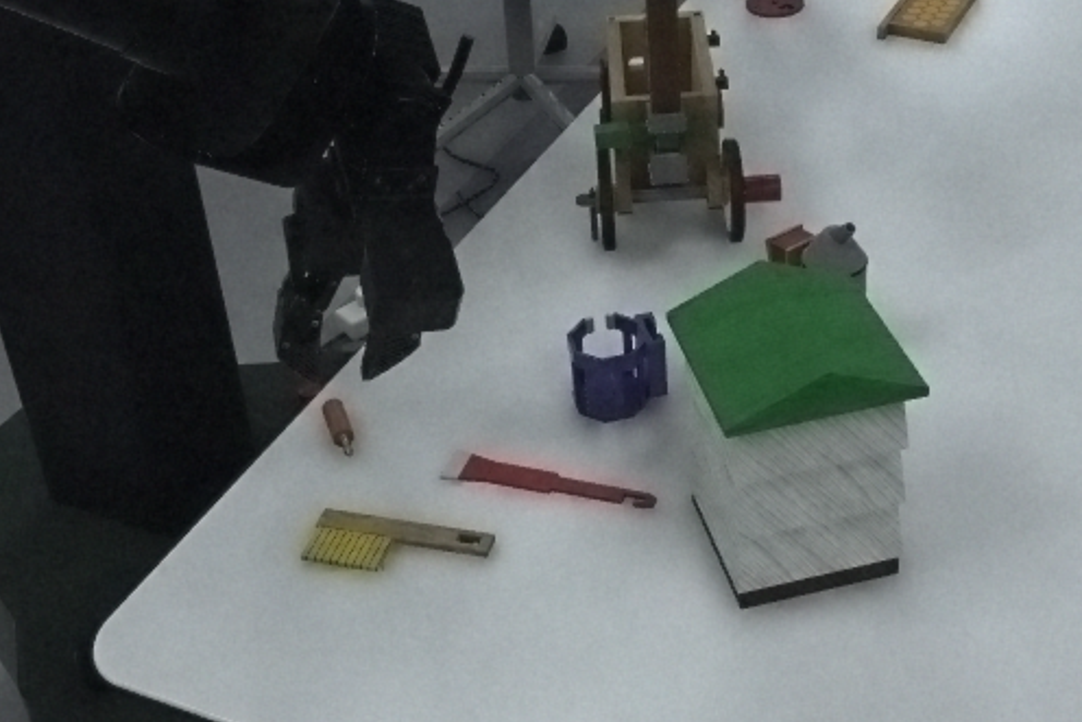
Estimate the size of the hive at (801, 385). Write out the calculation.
Real size ≈ 18.7 cm
Edge pixels: (785, 264), (828, 588)
Size in pixels = √((828 − 785)² + (588 − 264)²) = 327 px
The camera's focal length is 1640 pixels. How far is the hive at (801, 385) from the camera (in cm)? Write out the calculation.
Depth = focal length × real size / size in pixels = 1640 × 18.7 / 327 = 93.8 cm
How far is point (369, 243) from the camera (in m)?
0.881
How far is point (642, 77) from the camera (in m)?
1.370
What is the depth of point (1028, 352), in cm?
112.4
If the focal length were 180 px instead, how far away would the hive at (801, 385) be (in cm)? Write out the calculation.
Depth = focal length × real size / size in pixels = 180 × 18.7 / 327 = 10.3 cm
